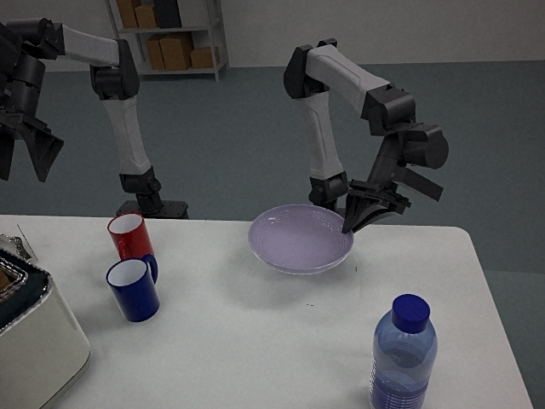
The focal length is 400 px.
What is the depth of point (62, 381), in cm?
60.3
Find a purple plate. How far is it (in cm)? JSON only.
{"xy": [282, 239], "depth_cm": 79.2}
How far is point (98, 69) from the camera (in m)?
0.958
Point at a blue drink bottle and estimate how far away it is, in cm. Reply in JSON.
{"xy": [390, 382], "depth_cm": 49.1}
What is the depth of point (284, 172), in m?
2.635
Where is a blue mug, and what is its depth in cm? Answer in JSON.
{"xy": [129, 279], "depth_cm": 74.6}
